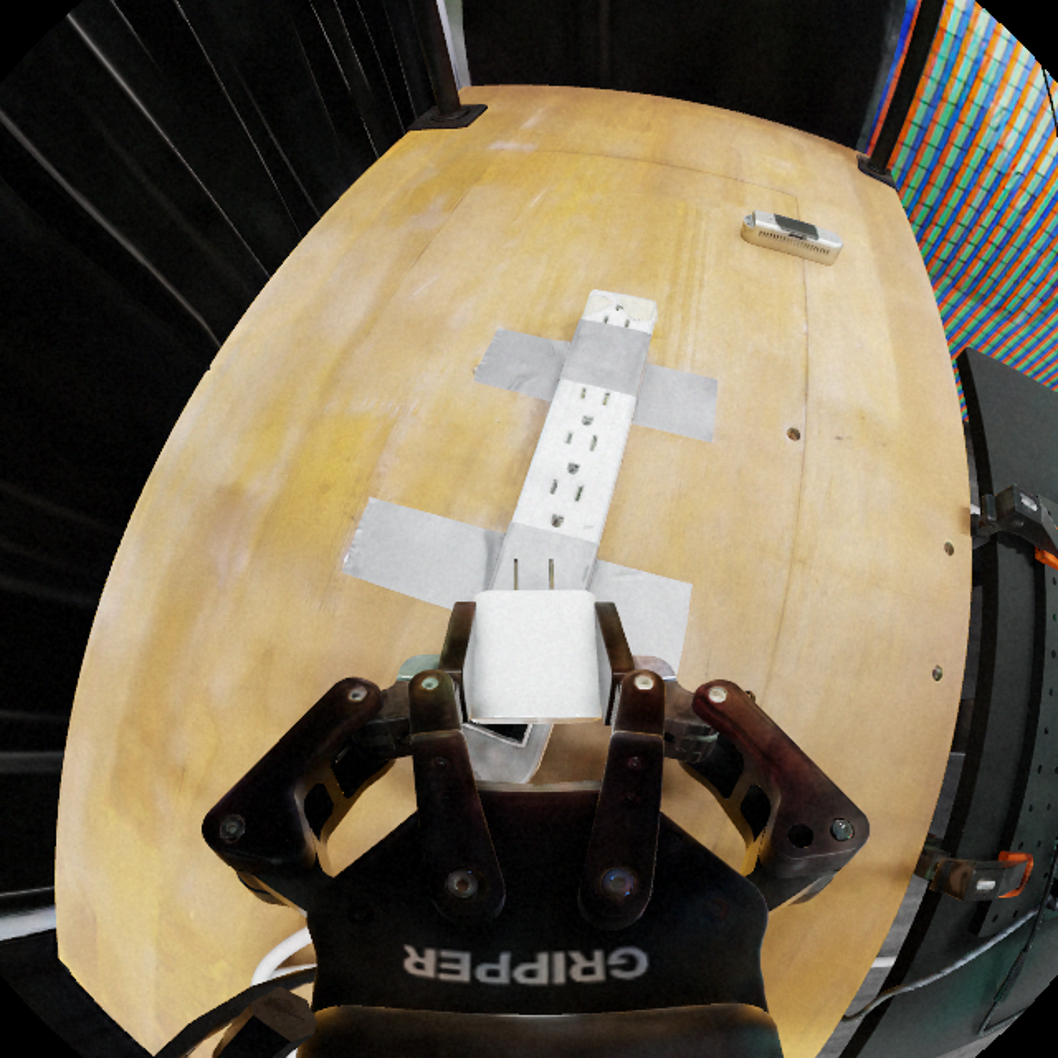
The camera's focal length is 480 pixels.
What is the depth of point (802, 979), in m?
0.15
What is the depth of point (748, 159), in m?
0.36
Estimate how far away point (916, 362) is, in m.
0.27
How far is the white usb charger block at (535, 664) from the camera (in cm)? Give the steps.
True span ≈ 4.3 cm
Endpoints: (535, 590), (535, 723)
Span in the image = 723 - 590 = 133 px
Distance = focal length · true span / span in the image = 480 · 4.3 / 133 = 15.5 cm
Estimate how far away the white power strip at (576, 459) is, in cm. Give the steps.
True span ≈ 4.2 cm
Endpoints: (535, 448), (618, 471)
Span in the image = √((618 - 535)² + (471 - 448)²) = 86 px
Distance = focal length · true span / span in the image = 480 · 4.2 / 86 = 23.4 cm
